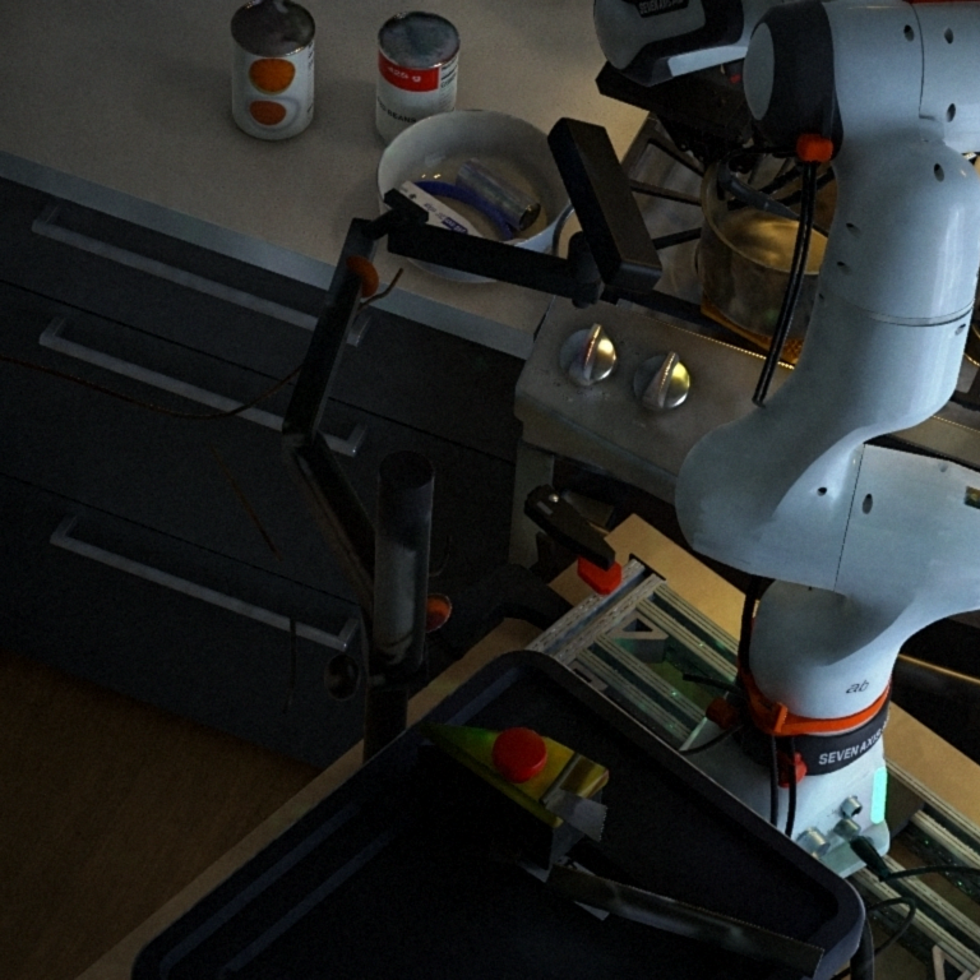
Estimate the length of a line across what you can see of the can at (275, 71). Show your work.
Real size ≈ 7.4 cm
Opposite edges: (232, 71), (313, 71)
Apparent size = 313 - 232 = 81 px
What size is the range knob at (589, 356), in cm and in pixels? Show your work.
Real size ≈ 5.2 cm
Opposite edges: (562, 370), (615, 344)
Apparent size = √((615 - 562)² + (370 - 344)²) = 59 px
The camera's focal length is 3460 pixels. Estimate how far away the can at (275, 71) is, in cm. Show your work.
Distance = focal length · real size / apparent size = 3460 · 7.4 / 81 = 316.1 cm
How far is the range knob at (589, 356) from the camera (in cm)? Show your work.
Distance = focal length · real size / apparent size = 3460 · 5.2 / 59 = 304.9 cm
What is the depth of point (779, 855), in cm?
254.5
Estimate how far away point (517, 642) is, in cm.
290.7
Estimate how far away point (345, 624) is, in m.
3.55
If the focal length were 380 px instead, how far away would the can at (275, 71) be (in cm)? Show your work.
Distance = focal length · real size / apparent size = 380 · 7.4 / 81 = 34.7 cm
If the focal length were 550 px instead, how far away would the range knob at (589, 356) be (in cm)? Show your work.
Distance = focal length · real size / apparent size = 550 · 5.2 / 59 = 48.5 cm
